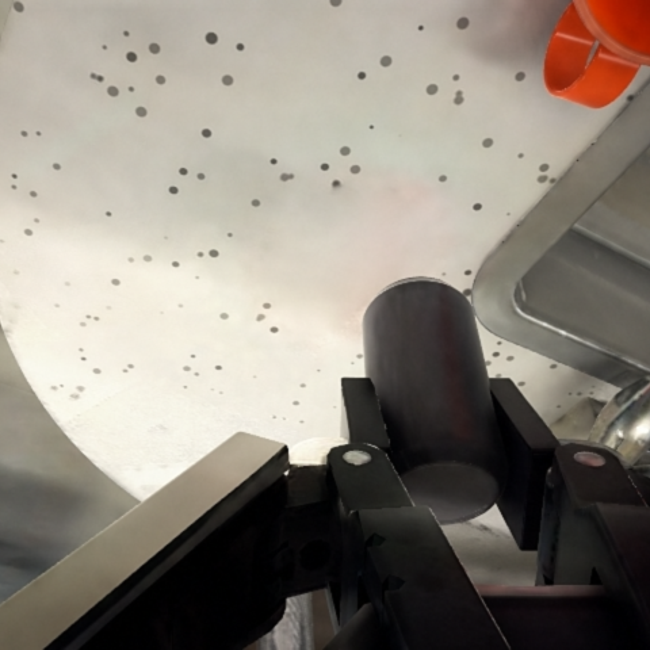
Lateral shift needed to align the end effector with the tap lever at (649, 402)? Roughly is fine. Don't use digits.

right four inches

What's the along-axis gap between the gripper tips and the tap lever at (649, 402)? Roughly is fine. Don't use digits.

three inches

